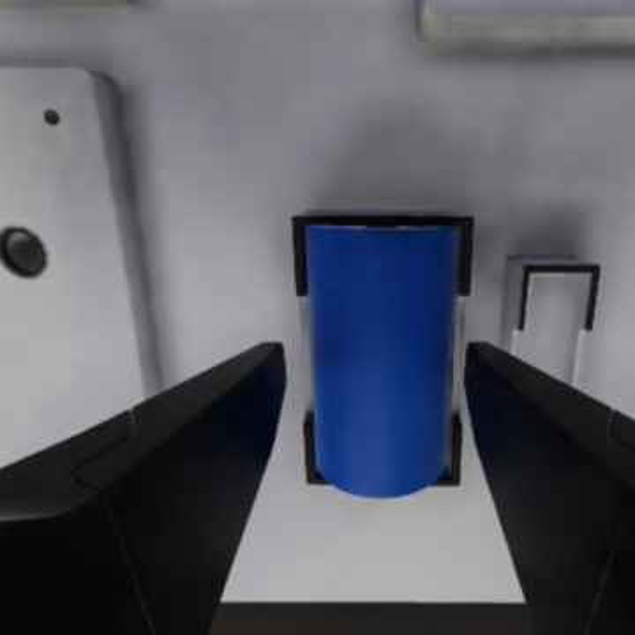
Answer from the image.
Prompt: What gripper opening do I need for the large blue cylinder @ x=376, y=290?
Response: 0.03 m

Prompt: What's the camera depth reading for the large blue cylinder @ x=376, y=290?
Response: 0.08 m

